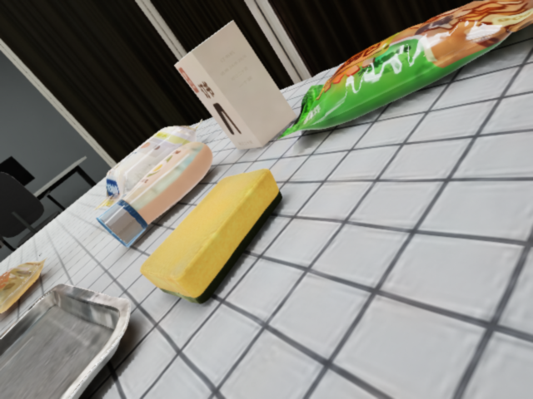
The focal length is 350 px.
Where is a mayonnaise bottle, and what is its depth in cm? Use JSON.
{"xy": [157, 193], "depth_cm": 40.9}
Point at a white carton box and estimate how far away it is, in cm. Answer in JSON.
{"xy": [226, 78], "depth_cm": 39.0}
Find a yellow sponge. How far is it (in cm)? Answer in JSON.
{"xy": [179, 265], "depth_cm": 22.4}
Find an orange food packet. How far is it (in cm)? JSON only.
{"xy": [10, 281], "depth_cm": 53.4}
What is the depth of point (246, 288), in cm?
21.9
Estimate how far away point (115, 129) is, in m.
1.485
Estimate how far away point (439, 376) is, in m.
0.117
